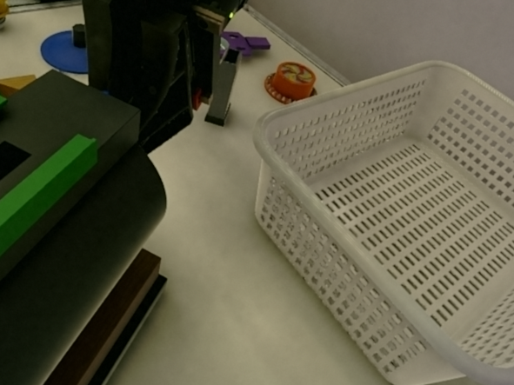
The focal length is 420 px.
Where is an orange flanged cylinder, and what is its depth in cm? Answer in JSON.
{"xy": [290, 86], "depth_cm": 57.9}
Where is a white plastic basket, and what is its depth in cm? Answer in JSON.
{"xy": [384, 339], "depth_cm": 31.8}
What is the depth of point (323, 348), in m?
0.35
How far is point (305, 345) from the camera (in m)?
0.35
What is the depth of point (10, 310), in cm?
16.7
